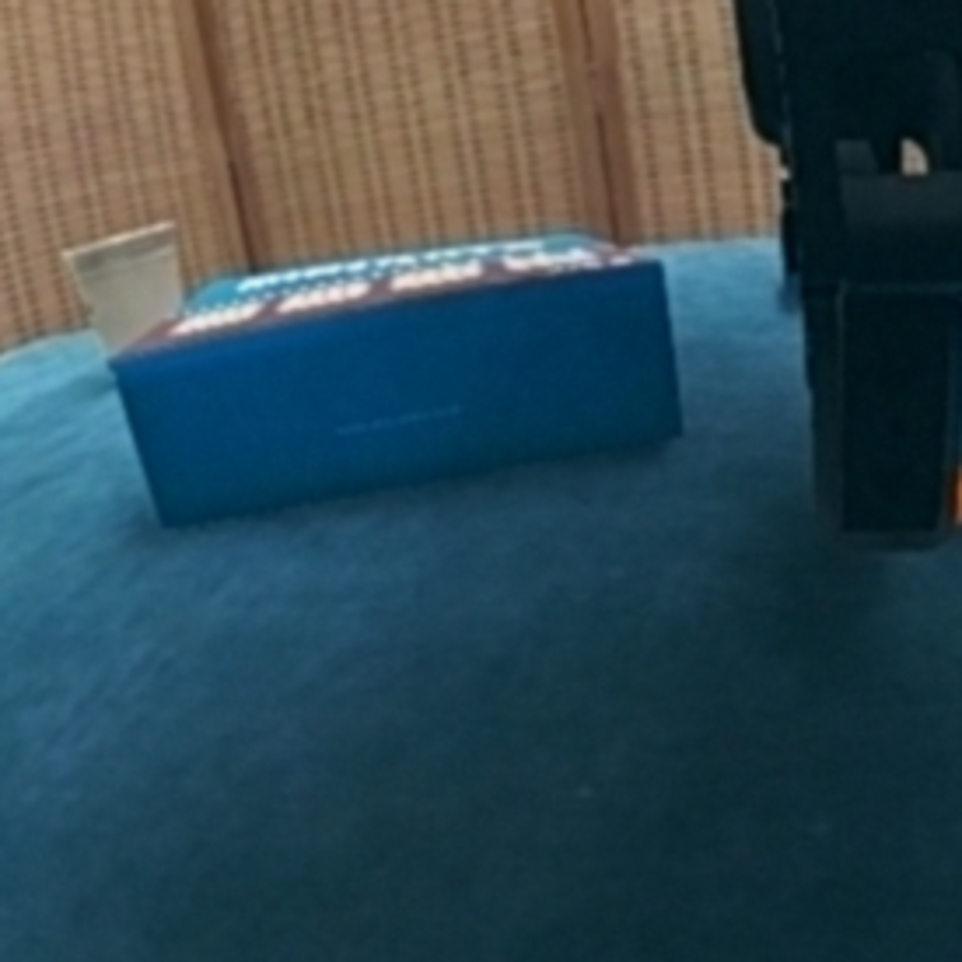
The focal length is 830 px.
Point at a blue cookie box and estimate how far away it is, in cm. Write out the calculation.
Location: (229, 439)
Edges: (126, 417), (671, 319)
Size in the image = √((671 − 126)² + (417 − 319)²) = 554 px
Physical size ≈ 16.3 cm
Depth = focal length × physical size ÷ size in the image = 830 × 16.3 ÷ 554 = 24.4 cm
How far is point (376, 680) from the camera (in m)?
0.157
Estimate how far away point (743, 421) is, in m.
0.251
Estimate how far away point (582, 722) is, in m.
0.137
